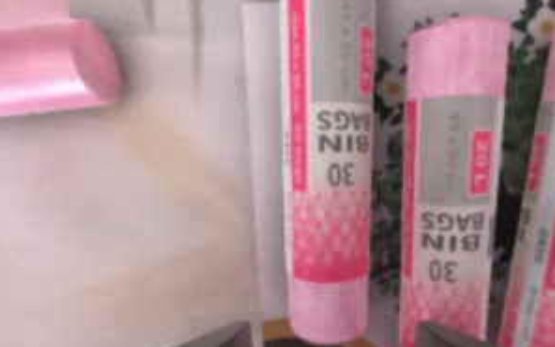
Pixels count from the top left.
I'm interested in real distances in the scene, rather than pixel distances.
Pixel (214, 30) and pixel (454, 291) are 115 mm apart.
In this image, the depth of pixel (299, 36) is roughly 100 mm.
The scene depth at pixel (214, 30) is 133 mm.
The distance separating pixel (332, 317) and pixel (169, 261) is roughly 70 mm.
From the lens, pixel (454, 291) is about 94 mm away.
